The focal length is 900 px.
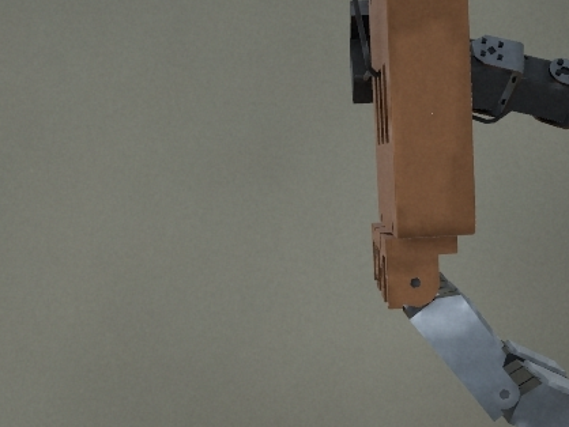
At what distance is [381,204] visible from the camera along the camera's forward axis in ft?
1.59

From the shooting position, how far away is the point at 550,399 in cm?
40.6

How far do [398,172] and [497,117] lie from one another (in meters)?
0.17

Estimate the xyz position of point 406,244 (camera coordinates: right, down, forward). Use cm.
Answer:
(5.5, 1.4, 40.6)

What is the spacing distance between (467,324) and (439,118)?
0.09 meters

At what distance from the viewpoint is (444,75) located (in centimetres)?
39.4

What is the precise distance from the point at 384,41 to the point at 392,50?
0.02 meters

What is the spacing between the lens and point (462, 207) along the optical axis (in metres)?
0.40

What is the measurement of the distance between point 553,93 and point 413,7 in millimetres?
168

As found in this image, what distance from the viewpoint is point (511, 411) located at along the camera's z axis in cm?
41.1

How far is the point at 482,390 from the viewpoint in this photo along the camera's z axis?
0.41 meters

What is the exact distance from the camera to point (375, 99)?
1.627 feet

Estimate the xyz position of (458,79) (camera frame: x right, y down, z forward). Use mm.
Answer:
(76, -59, 393)

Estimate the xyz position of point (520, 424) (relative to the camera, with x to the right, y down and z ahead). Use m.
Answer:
(0.110, 0.099, 0.407)

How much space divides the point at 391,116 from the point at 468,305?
9.4cm

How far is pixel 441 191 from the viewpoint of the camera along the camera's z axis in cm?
39.7

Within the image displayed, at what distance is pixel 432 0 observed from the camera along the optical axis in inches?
15.42
